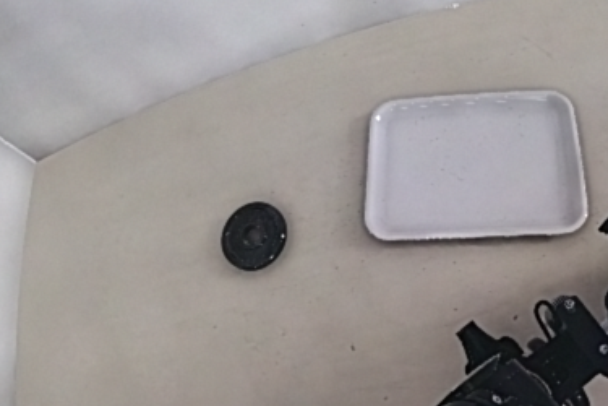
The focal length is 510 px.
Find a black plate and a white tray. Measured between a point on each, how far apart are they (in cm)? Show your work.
Black plate: at (237, 226), depth ~ 64.9 cm
White tray: at (490, 156), depth ~ 60.6 cm
Difference across the image ~ 33.3 cm
Depth difference = 64.9 - 60.6 = 4.3 cm
Total distance = sqrt(difference across the image**2 + depth difference**2) = sqrt(33.3**2 + 4.3**2) = 33.6 cm
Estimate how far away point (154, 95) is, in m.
0.761
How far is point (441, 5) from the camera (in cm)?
70.5
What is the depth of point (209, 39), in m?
0.684
